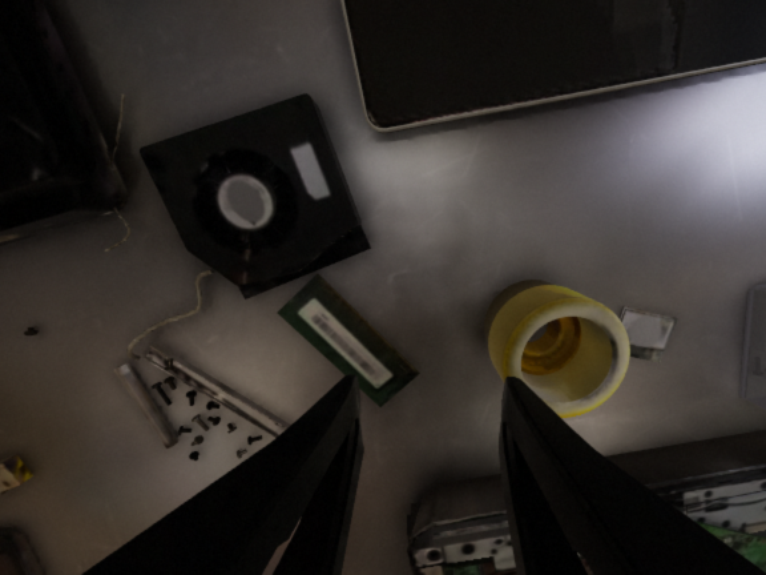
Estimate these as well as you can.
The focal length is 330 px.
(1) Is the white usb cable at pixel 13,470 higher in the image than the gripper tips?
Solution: no
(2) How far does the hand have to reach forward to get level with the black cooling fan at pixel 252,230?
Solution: 5.7 cm
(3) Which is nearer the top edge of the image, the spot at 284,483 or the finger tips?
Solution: the finger tips
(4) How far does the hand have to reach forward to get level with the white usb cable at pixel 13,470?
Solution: 2.4 cm
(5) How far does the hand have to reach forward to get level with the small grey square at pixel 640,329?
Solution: 6.5 cm
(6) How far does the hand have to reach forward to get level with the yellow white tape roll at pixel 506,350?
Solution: 2.6 cm
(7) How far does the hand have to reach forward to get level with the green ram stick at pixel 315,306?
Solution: 5.8 cm
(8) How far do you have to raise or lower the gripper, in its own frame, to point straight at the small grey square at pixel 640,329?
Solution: 2.1 cm down
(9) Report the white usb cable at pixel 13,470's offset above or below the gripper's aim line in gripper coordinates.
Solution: 8.1 cm down
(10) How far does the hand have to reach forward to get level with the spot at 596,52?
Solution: 8.1 cm
